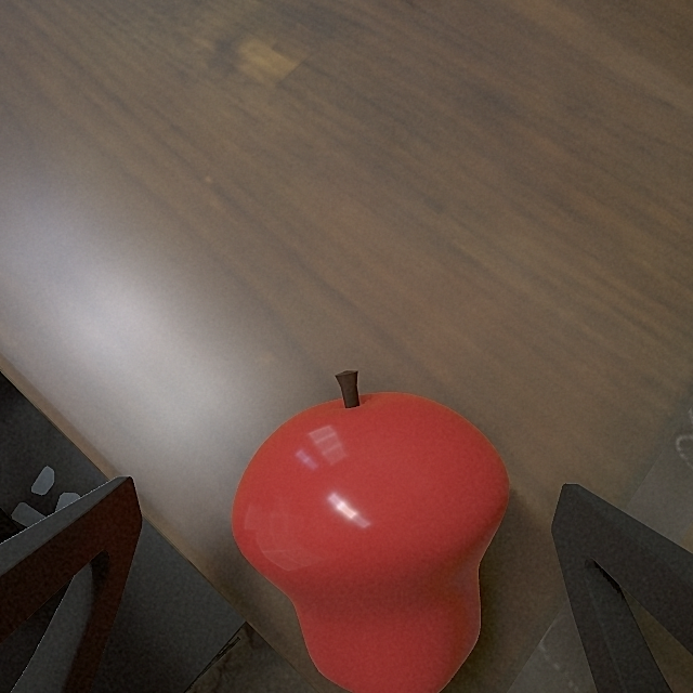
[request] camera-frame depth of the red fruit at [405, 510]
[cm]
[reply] 8.0 cm
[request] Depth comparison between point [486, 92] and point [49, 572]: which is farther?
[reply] Point [486, 92]
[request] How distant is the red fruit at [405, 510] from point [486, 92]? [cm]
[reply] 15.6 cm
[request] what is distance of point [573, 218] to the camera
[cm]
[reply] 16.1 cm
